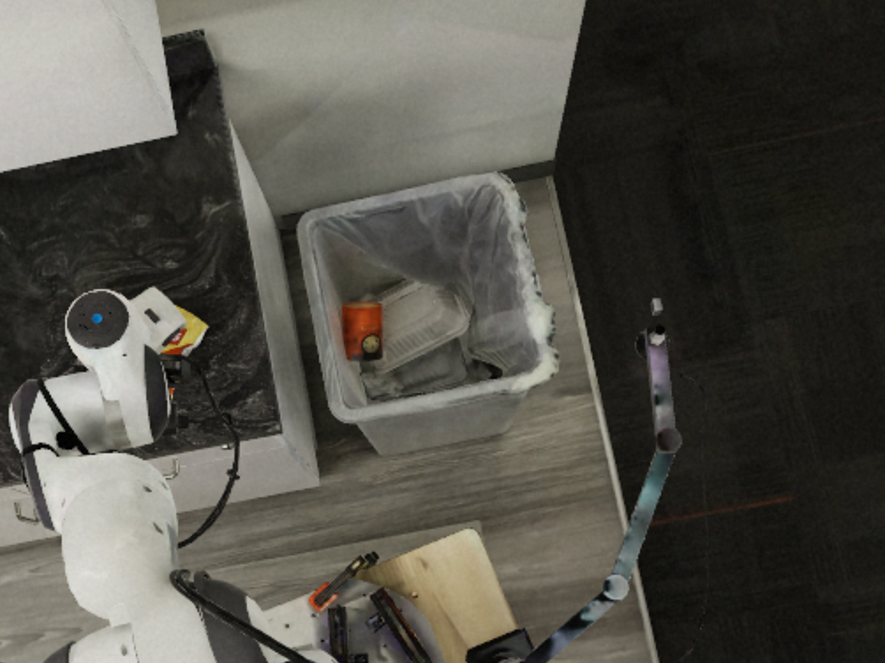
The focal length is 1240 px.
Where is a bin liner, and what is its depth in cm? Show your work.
Position in the image: (374, 247)
Edge pixels: (312, 320), (537, 275)
Size in the image = sqrt((537 - 312)^2 + (320 - 275)^2) = 229 px
Real size: about 37.8 cm
Depth = focal length * real size / size in the image = 1240 * 37.8 / 229 = 204.7 cm
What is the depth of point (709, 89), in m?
2.79
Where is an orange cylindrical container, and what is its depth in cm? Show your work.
Position in the image: (369, 314)
Edge pixels: (362, 301), (362, 361)
Size in the image = 361 - 301 = 60 px
Real size: about 11.7 cm
Depth = focal length * real size / size in the image = 1240 * 11.7 / 60 = 241.8 cm
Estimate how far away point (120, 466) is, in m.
1.20
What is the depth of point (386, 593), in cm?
176.6
